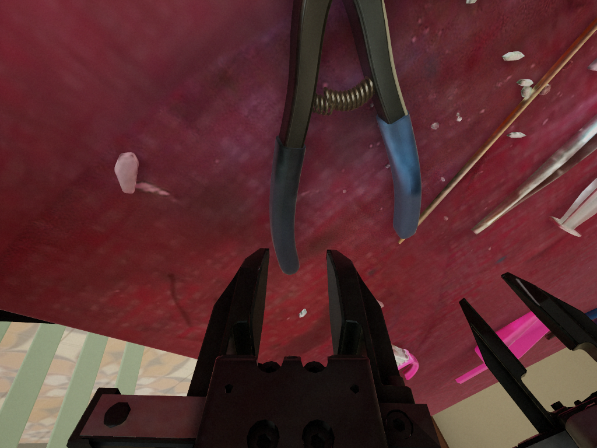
the metal tweezers located at (540, 178) depth (from camera): 7.7 in
the wooden skewer located at (483, 149)/the small pale tapered chip located at (123, 174) farther from lens: the wooden skewer
farther item, the pliers located at (404, 159) vs the point at (521, 287): the point at (521, 287)
Euclidean distance the pliers located at (404, 159) to the wooden skewer located at (483, 149): 2.4 in
distance camera to the point at (550, 367): 58.4 in
the point at (301, 76) depth (from camera): 4.2 in
distance from camera to the point at (291, 385): 2.4 in
the point at (294, 447) z distance from camera: 2.1 in
